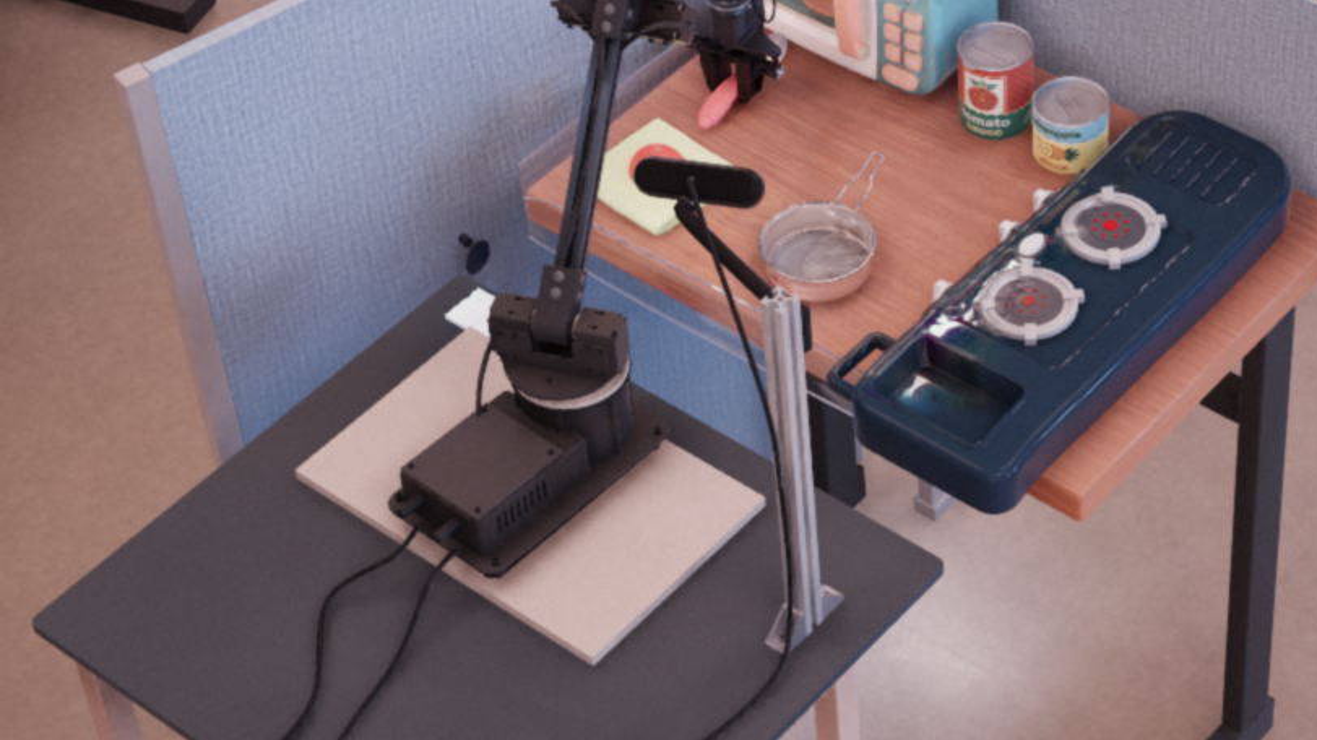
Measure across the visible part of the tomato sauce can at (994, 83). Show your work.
Actual size ≈ 10.3 cm
Endpoints: (994, 21), (994, 139)
Size in the image = 139 − 21 = 118 px
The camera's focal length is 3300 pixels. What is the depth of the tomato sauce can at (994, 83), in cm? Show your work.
Distance = focal length × actual size ÷ size in the image = 3300 × 10.3 ÷ 118 = 288.1 cm
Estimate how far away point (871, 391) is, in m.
2.607
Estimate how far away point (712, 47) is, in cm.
290.7
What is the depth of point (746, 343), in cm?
229.2
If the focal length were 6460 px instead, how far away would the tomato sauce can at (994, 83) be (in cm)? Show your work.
Distance = focal length × actual size ÷ size in the image = 6460 × 10.3 ÷ 118 = 563.9 cm
